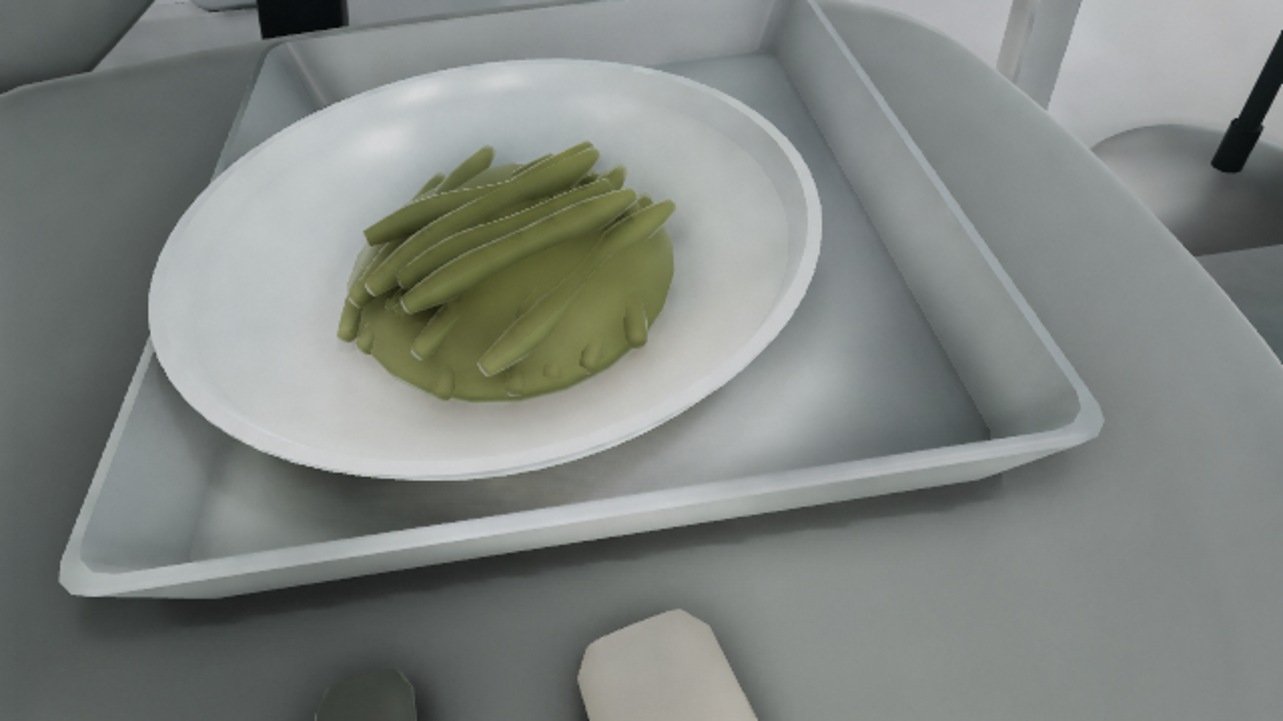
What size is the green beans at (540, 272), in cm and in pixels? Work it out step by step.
Physical size ≈ 7.8 cm
Endpoints: (351, 272), (673, 272)
Size in the image = 673 - 351 = 322 px
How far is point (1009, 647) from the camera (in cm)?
14.4
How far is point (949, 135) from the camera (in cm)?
25.9
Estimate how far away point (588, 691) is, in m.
0.137
